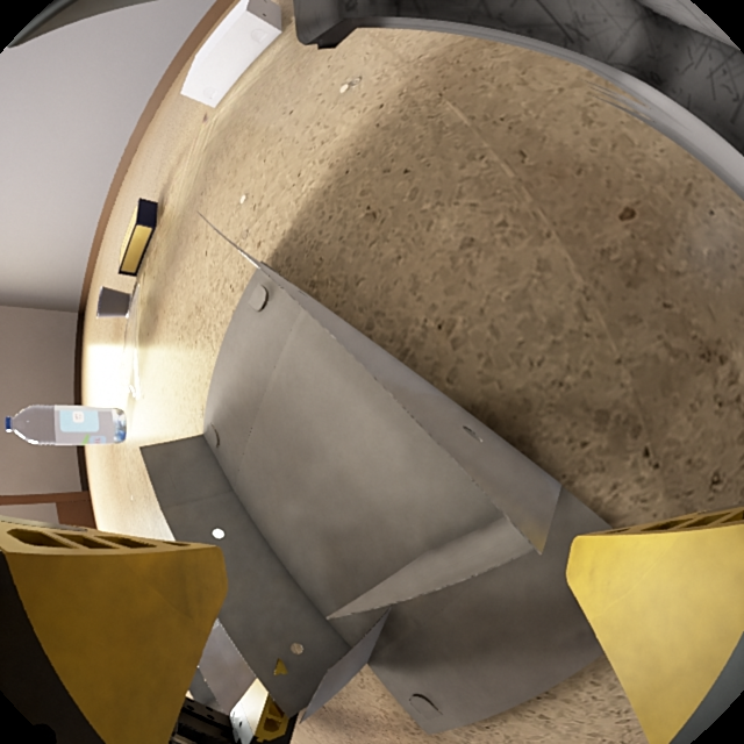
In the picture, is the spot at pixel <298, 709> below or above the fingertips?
below
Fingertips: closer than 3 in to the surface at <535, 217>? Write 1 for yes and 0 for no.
0
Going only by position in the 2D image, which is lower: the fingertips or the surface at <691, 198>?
the fingertips
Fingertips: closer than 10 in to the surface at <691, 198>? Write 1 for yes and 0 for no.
1
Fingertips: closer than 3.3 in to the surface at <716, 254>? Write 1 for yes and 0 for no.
0
